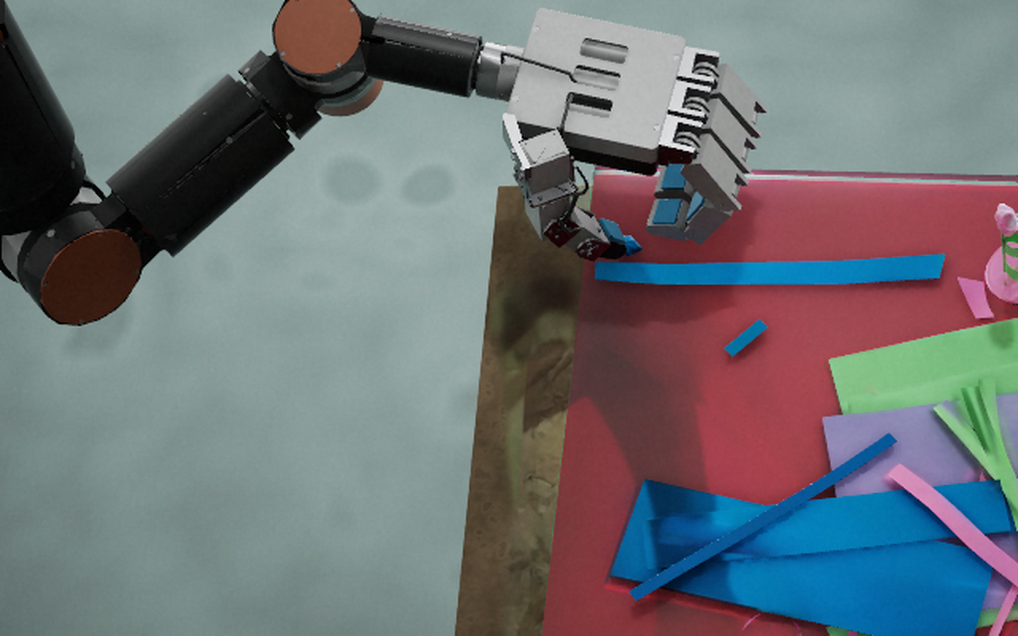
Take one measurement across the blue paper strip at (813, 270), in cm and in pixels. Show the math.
Physical size ≈ 25.9 cm
Endpoints: (595, 276), (941, 268)
Size in pixels = √((941 − 595)² + (276 − 268)²) = 346 px
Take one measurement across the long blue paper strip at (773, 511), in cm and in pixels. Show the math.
Physical size ≈ 22.4 cm
Endpoints: (633, 597), (893, 438)
Size in pixels = √((893 − 633)² + (597 − 438)²) = 305 px
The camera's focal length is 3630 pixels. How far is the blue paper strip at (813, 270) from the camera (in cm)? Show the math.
Depth = focal length × physical size / size in pixels = 3630 × 25.9 / 346 = 271.7 cm
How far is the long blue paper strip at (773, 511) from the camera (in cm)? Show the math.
Depth = focal length × physical size / size in pixels = 3630 × 22.4 / 305 = 266.6 cm
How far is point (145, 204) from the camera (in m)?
2.685
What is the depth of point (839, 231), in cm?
274.3
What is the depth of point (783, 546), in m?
2.591
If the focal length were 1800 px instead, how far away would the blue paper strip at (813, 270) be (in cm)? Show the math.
Depth = focal length × physical size / size in pixels = 1800 × 25.9 / 346 = 134.7 cm
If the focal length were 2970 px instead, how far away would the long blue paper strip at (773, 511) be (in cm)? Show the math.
Depth = focal length × physical size / size in pixels = 2970 × 22.4 / 305 = 218.1 cm
